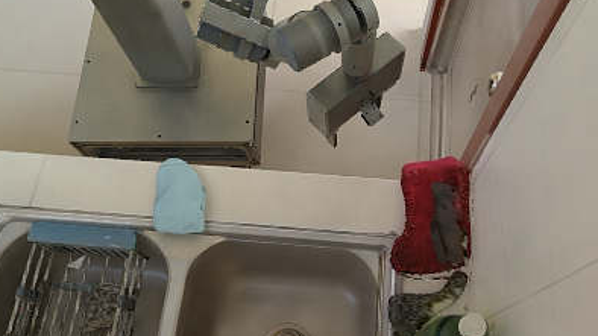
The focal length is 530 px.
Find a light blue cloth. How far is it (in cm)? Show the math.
Pixel: (179, 202)
Edges: (178, 234), (182, 161)
Apparent span = sqrt((182 - 178)**2 + (234 - 161)**2) = 73 px
Real span ~ 14.0 cm
Depth = focal length * real span / apparent span = 530 * 14.0 / 73 = 101.6 cm
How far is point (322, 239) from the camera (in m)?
0.955
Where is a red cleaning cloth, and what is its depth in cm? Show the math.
Pixel: (413, 242)
Edges: (430, 160), (430, 273)
Apparent span = 273 - 160 = 113 px
Real span ~ 21.2 cm
Depth = focal length * real span / apparent span = 530 * 21.2 / 113 = 99.4 cm
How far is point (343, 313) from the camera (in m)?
1.096
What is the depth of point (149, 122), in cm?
150.3
